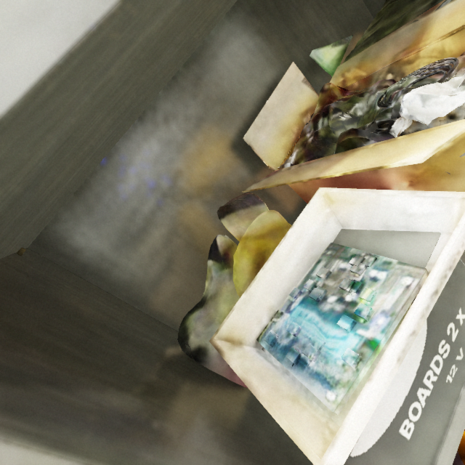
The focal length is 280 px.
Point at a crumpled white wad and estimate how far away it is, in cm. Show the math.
Position in the image: (419, 101)
Endpoints: (420, 86), (435, 118)
Apparent size = sqrt((435 - 420)^2 + (118 - 86)^2) = 35 px
True size: about 3.9 cm
Distance = focal length * true size / apparent size = 280 * 3.9 / 35 = 31.2 cm
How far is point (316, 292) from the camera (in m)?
0.257
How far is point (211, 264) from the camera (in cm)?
41.0
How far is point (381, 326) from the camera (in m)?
0.203
